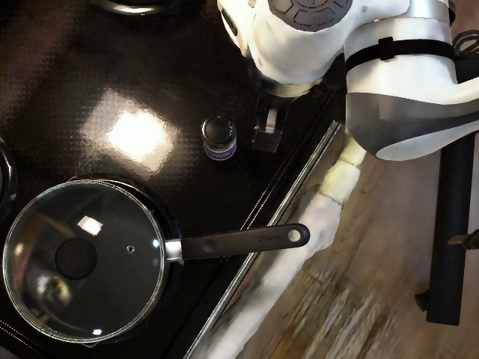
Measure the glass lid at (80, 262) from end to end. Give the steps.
True size ≈ 20.4 cm
Endpoints: (24, 319), (141, 203)
Size in the image = √((141 - 24)² + (319 - 203)²) = 165 px
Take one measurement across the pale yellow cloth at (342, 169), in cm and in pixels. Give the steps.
True size ≈ 4.2 cm
Endpoints: (333, 165), (359, 176)
Size in the image = √((359 - 333)² + (176 - 165)²) = 28 px
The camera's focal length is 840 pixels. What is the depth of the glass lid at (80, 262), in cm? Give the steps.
Depth = focal length · true size / size in the image = 840 · 20.4 / 165 = 103.9 cm
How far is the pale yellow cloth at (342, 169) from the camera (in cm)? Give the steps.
Depth = focal length · true size / size in the image = 840 · 4.2 / 28 = 126.0 cm
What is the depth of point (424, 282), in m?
2.055
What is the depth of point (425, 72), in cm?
70.9
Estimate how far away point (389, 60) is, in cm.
71.4
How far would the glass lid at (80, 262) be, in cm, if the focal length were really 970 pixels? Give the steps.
Depth = focal length · true size / size in the image = 970 · 20.4 / 165 = 119.9 cm
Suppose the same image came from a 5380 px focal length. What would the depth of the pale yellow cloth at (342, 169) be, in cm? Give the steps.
Depth = focal length · true size / size in the image = 5380 · 4.2 / 28 = 807.0 cm
